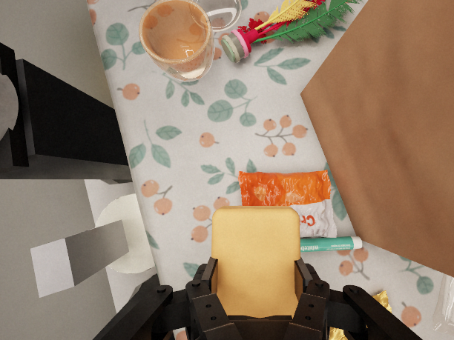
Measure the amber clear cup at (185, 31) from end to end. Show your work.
True size ≈ 8.0 cm
Edges: (154, 63), (205, 12)
Apparent size = sqrt((205 - 154)^2 + (63 - 12)^2) = 72 px
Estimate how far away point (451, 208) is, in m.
0.158
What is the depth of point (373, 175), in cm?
22.9
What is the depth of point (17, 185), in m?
0.996
